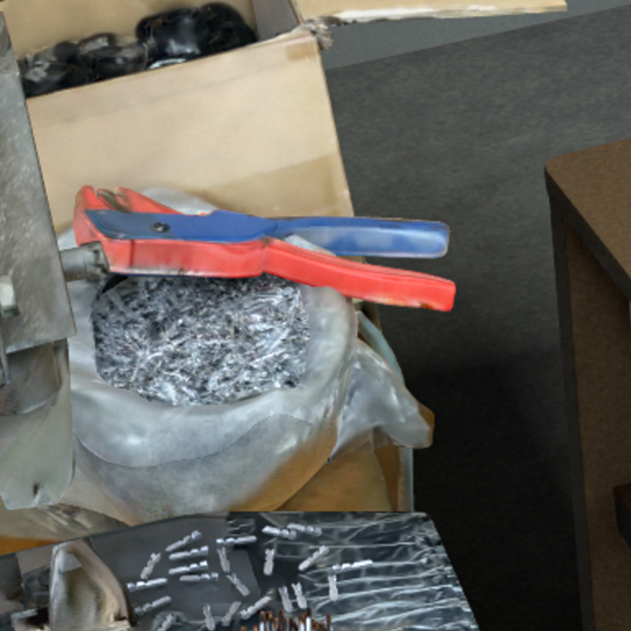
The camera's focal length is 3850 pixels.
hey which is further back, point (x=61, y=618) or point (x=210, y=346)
point (x=210, y=346)

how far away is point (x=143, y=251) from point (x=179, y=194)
about 0.3 feet

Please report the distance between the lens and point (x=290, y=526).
about 5.4 feet

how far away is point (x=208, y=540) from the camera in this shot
about 5.4 feet

